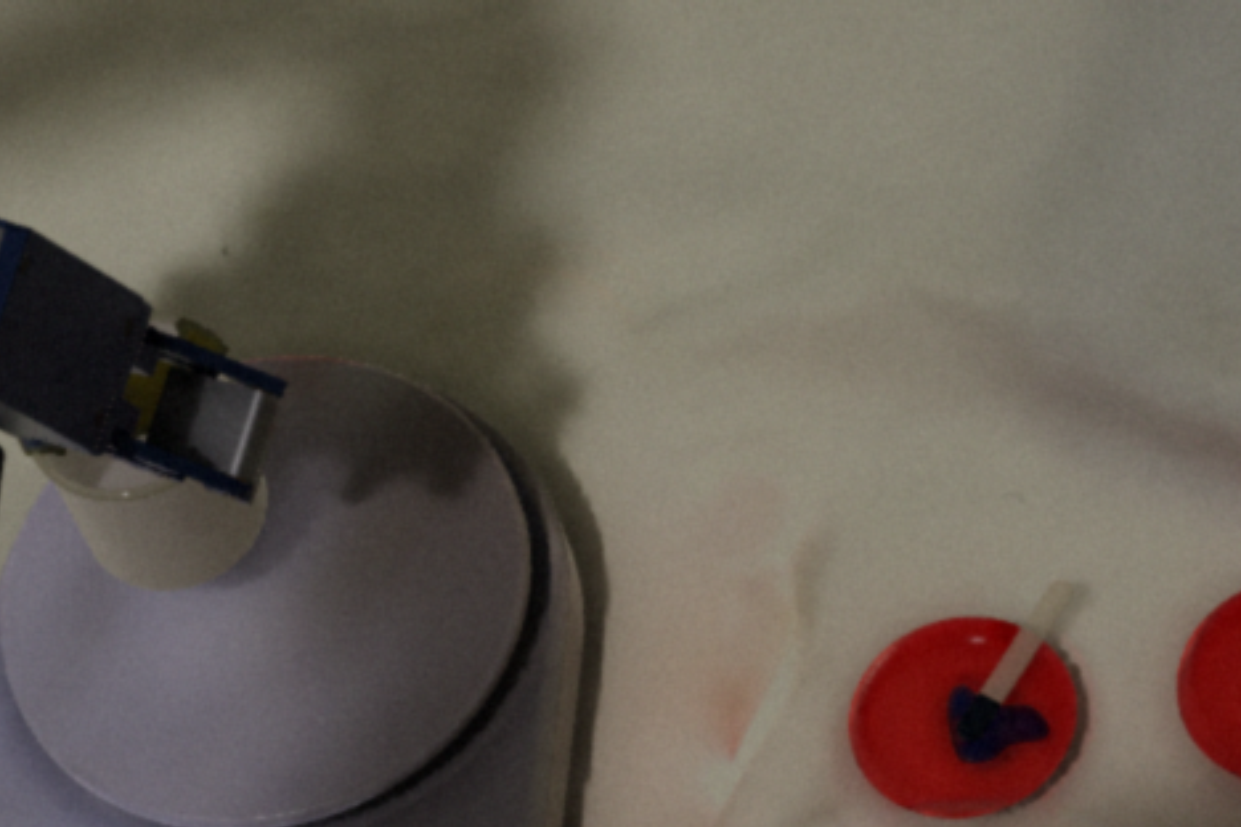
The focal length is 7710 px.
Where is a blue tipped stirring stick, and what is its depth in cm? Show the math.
Position in the image: (1024, 650)
Opposite edges: (963, 739), (1068, 581)
Size in the image = sqrt((1068 - 963)**2 + (739 - 581)**2) = 190 px
Real size ~ 5.1 cm
Depth = focal length * real size / size in the image = 7710 * 5.1 / 190 = 207.0 cm
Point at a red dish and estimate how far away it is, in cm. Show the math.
Position in the image: (971, 780)
Opposite edges: (848, 718), (1075, 718)
Size in the image = 1075 - 848 = 227 px
Real size ~ 6.0 cm
Depth = focal length * real size / size in the image = 7710 * 6.0 / 227 = 203.8 cm
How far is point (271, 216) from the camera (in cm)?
213.9
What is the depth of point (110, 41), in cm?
218.0
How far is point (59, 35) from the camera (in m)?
2.185
